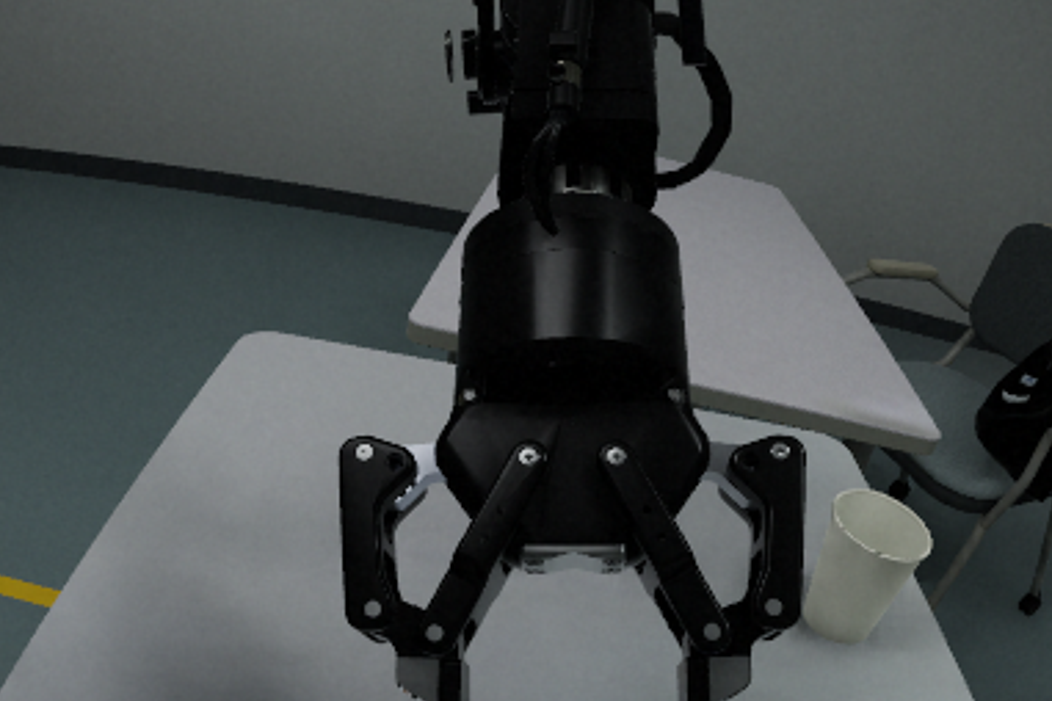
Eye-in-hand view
### What would the cup located at (876, 528) measure tip to tip?
0.108 metres

